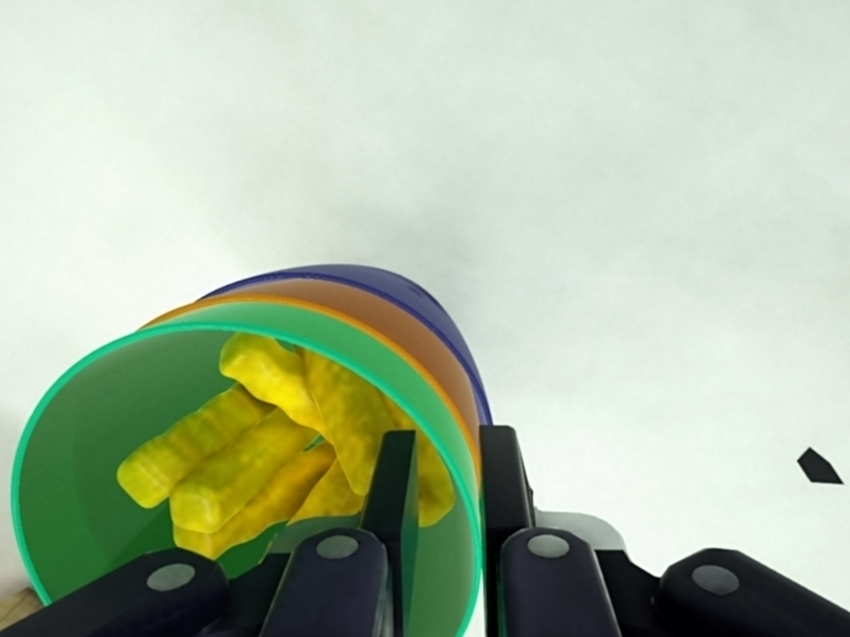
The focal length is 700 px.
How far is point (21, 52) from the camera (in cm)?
19.4
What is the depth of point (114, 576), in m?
0.081
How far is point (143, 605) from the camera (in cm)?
7.6
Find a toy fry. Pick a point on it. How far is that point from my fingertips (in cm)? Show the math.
Where the fingertips would meet: pixel (450, 478), depth ~ 13.3 cm
Toy fry: pixel (191, 497), depth ~ 13.7 cm
Ahead = object depth - fingertip depth = 13.7 - 13.3 = 0.4 cm
Right of the fingertips ~ -5.1 cm
Down from the fingertips ~ 0.4 cm
Straight-line distance = sqrt(ahead**2 + right**2 + down**2) = sqrt(0.4**2 + (-5.1)**2 + 0.4**2) = 5.1 cm
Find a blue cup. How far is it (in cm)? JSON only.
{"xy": [351, 276], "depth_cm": 13.7}
